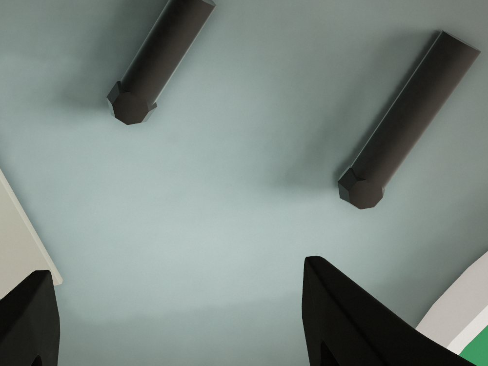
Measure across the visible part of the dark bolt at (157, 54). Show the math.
Real span: about 1.6 cm
Edge pixels: (142, 44), (177, 67)
Span in pixels = sqrt((177 - 142)^2 + (67 - 44)^2) = 42 px
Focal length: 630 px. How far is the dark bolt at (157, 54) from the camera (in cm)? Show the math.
Distance = focal length * real span / span in pixels = 630 * 1.6 / 42 = 24.0 cm
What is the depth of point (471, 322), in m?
0.27
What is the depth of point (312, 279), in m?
0.10
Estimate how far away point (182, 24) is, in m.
0.23
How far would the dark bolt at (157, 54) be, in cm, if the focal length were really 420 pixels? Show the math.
Distance = focal length * real span / span in pixels = 420 * 1.6 / 42 = 16.0 cm
